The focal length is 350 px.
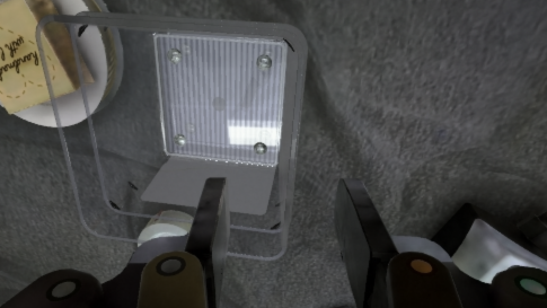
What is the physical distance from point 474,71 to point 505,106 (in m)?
0.030

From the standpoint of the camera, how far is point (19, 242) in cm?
31.6

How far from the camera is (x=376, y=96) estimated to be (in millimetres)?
221

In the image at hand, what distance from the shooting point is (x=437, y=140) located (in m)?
0.229

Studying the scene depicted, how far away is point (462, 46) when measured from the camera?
0.678 feet

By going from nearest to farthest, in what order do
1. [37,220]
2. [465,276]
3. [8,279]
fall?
[465,276] < [37,220] < [8,279]

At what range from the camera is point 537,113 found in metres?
0.215

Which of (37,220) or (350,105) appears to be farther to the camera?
(37,220)

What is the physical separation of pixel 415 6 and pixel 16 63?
0.220 meters

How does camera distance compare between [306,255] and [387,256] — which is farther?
[306,255]

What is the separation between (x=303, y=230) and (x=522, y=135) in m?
0.154

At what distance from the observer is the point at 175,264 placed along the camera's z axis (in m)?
0.068

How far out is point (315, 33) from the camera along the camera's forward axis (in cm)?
21.1

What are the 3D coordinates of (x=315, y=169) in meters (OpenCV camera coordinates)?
(0.029, 0.012, 0.247)

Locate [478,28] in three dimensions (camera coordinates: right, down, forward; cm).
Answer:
(11.3, -6.8, 20.2)

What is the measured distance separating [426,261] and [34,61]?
21.2 centimetres

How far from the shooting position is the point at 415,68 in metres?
0.213
